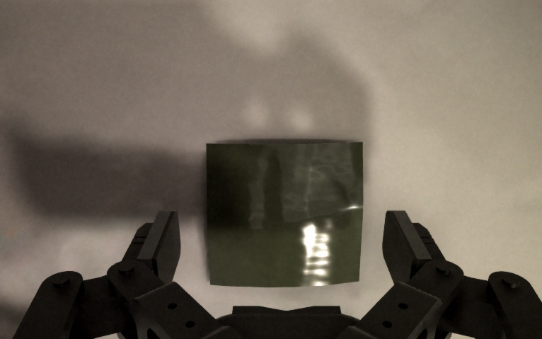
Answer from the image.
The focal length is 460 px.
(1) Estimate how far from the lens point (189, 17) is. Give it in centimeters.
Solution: 20.3cm
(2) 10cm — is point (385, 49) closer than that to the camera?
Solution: nope
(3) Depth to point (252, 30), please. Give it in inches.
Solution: 8.0in
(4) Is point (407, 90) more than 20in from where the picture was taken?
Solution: nope
